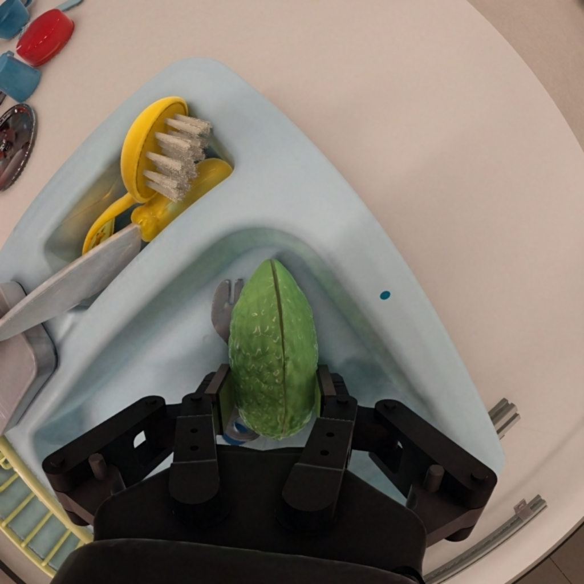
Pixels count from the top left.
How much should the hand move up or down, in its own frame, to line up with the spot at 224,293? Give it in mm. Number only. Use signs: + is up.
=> 46
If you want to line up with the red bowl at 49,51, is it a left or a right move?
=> left
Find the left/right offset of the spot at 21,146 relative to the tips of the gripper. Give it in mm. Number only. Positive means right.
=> -257
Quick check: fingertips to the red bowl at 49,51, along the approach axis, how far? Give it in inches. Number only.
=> 2.5
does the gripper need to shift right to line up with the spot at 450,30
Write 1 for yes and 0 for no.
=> 1
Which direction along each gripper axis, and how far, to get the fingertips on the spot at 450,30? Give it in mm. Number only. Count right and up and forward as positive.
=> [162, 291, 78]
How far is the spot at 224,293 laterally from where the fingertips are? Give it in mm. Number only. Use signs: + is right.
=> -27
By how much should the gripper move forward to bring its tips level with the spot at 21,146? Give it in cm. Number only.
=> 6.4
